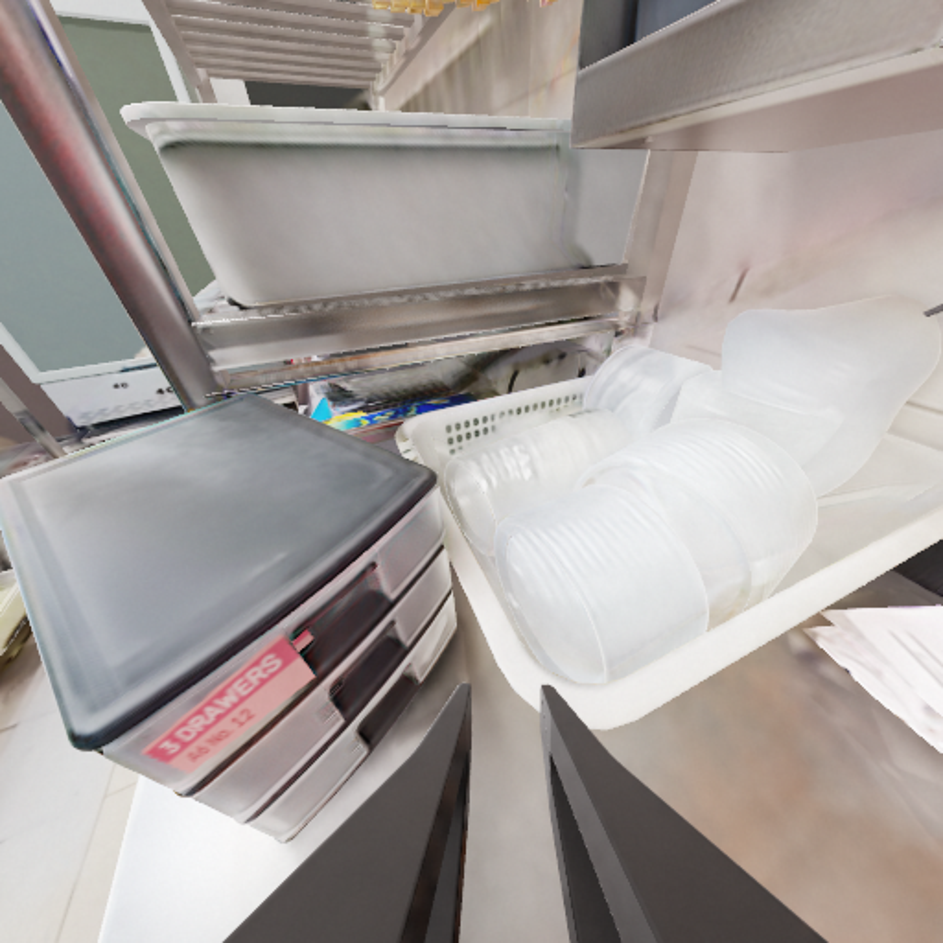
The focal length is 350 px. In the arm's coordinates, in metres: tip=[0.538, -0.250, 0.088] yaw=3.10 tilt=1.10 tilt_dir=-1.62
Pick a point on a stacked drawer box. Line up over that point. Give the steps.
Stacked drawer box: pixel (288, 636)
Spot straight below the gripper: (500, 828)
Gap right in the image ~ -0.085 m
Gap up in the image ~ 0.031 m
Image right, in the arm's axes = (cos(yaw), sin(yaw)) = (cos(3.10), sin(3.10)) = (-0.999, 0.042)
Image up, in the arm's axes = (-sin(yaw), cos(yaw)) = (-0.042, -0.999)
Move = gap right * image right + gap up * image up = -0.085 * (-0.999, 0.042) + 0.031 * (-0.042, -0.999) = (0.084, -0.035) m
New position = tip + move = (0.538, -0.250) + (0.084, -0.035) = (0.622, -0.285) m
Length of the move = sqrt(0.084**2 + (-0.035)**2) = 0.091 m
Lined up to begin with (within 0.02 m)? 0.091 >= 0.02, so no
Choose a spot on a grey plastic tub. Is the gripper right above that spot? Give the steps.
Grey plastic tub: pixel (249, 203)
Spot straight below the gripper: (500, 828)
Gap right in the image ~ -0.184 m
Gap up in the image ~ 0.289 m
Image right, in the arm's axes = (cos(yaw), sin(yaw)) = (cos(3.10), sin(3.10)) = (-0.999, 0.042)
Image up, in the arm's axes = (-sin(yaw), cos(yaw)) = (-0.042, -0.999)
Move = gap right * image right + gap up * image up = -0.184 * (-0.999, 0.042) + 0.289 * (-0.042, -0.999) = (0.172, -0.296) m
New position = tip + move = (0.538, -0.250) + (0.172, -0.296) = (0.710, -0.546) m
Length of the move = sqrt(0.172**2 + (-0.296)**2) = 0.342 m
Lined up (within 0.02 m)? 0.342 >= 0.02, so no
